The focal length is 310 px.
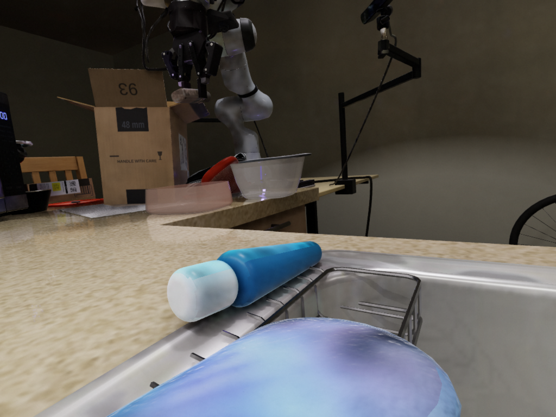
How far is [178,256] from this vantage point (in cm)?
29.3

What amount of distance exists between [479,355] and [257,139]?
4.138ft

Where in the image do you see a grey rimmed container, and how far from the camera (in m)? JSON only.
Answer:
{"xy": [250, 184], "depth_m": 0.736}

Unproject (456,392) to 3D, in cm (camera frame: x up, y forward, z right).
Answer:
(-11.6, 19.7, 11.3)

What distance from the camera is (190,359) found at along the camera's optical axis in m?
0.13

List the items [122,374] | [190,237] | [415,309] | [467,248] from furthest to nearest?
[190,237], [467,248], [415,309], [122,374]

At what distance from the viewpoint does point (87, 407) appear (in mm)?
104

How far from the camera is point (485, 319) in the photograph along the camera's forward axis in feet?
0.60

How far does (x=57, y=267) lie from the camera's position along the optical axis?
28.3cm

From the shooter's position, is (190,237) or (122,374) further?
(190,237)

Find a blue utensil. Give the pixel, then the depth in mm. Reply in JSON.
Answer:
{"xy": [206, 284], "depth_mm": 143}

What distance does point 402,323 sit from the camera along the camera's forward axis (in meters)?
0.14

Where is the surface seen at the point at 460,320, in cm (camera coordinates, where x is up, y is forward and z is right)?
(-6.9, 19.1, 11.2)

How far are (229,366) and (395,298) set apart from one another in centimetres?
15.5

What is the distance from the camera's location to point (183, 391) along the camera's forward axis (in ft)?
0.25

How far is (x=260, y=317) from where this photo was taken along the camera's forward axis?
0.494 feet

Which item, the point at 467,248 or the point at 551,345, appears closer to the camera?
the point at 551,345

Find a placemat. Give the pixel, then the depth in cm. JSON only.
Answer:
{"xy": [107, 209], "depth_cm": 75.5}

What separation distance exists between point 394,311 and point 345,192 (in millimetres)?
1350

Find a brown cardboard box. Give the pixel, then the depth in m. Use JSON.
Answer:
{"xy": [123, 117], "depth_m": 0.748}

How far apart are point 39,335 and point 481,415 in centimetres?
25.5
